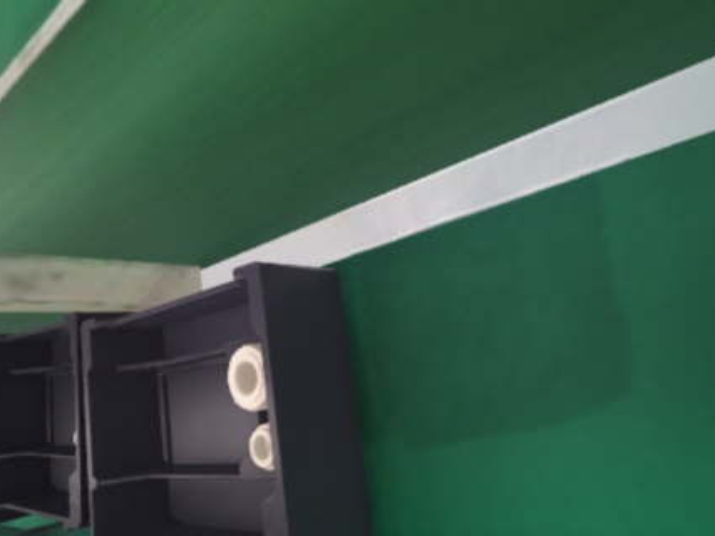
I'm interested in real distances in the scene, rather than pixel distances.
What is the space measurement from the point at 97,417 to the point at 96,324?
0.280ft

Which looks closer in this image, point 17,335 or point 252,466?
point 252,466

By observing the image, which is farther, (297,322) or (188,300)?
(188,300)

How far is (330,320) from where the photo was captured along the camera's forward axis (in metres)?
0.41

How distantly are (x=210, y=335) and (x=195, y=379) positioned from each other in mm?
47

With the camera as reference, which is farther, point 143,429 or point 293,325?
point 143,429

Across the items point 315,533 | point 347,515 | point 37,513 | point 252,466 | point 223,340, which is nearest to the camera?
point 315,533

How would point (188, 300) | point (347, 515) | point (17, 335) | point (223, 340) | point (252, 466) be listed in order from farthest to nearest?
point (17, 335), point (223, 340), point (188, 300), point (252, 466), point (347, 515)

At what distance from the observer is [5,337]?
67.2cm

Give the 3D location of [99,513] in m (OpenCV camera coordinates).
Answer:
(-0.227, 0.216, 0.493)

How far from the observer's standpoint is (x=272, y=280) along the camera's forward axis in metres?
0.38

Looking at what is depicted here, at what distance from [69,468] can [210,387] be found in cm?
30.5

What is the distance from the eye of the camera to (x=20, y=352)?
0.70m

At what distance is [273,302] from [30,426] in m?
0.52

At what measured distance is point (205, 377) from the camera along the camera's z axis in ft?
1.71

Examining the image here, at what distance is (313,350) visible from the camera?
39.2 cm

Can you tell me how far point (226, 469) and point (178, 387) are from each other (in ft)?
0.41

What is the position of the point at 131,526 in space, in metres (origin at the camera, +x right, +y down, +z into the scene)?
(-0.206, 0.235, 0.510)

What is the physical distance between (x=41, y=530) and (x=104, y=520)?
25.0cm

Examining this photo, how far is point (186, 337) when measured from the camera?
0.54 metres

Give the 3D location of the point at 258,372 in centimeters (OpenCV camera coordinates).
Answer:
(-6.7, 7.1, 38.1)

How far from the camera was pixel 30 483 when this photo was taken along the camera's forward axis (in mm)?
695

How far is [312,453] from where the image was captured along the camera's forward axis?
36.9cm
